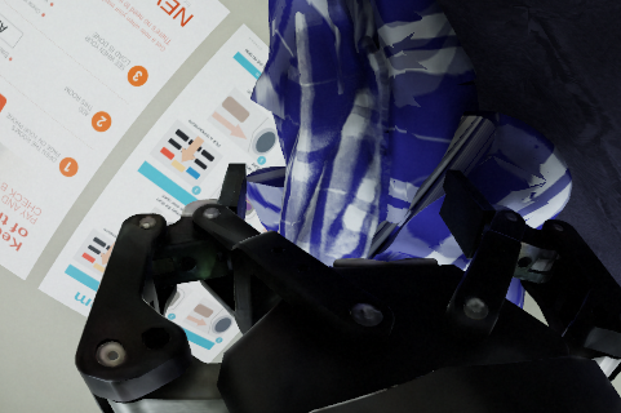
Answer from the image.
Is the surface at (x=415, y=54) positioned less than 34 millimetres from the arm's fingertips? no
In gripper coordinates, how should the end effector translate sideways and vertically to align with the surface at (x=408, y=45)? Go 27 millimetres right and 58 millimetres up.
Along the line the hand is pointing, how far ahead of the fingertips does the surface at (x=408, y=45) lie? About 6 millimetres.
